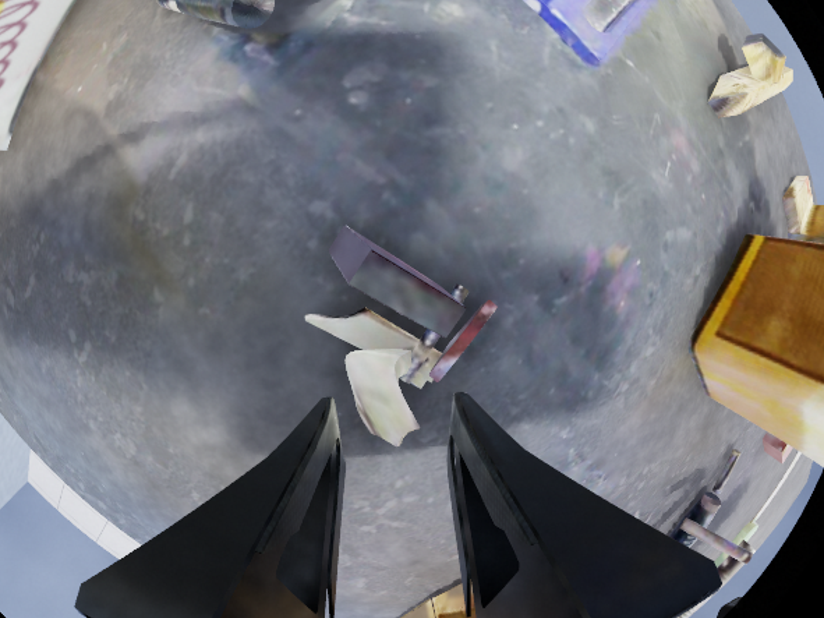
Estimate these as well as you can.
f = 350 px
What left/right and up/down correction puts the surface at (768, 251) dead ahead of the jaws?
19.1 centimeters to the right / 4.8 centimeters up.
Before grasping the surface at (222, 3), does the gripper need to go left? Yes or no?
Yes.
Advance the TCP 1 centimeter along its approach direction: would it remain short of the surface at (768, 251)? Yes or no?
Yes.
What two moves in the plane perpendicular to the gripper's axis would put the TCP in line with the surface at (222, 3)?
4.1 centimeters to the left / 11.1 centimeters up.
